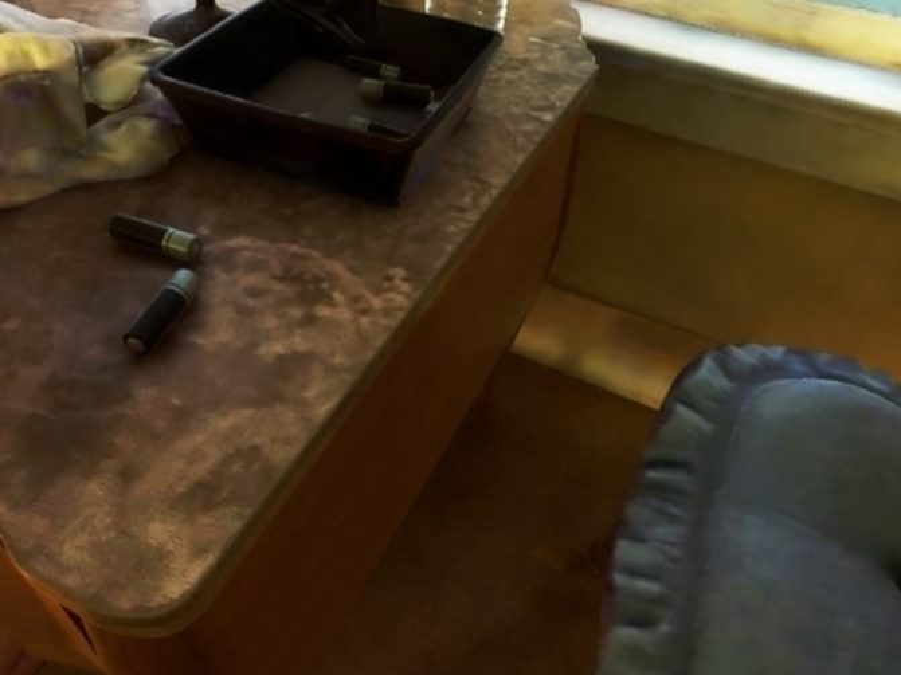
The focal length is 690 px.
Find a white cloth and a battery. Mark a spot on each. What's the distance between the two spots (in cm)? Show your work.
White cloth: at (30, 95), depth ≈ 36.3 cm
Battery: at (156, 240), depth ≈ 36.1 cm
Offset across the image ≈ 10.2 cm
Depth offset = 36.3 - 36.1 = 0.2 cm
Total distance = √(offset across the image² + depth offset²) = √(10.2² + 0.2²) = 10.2 cm
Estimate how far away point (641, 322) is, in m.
0.98
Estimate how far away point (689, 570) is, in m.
0.39
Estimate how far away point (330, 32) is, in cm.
42.2
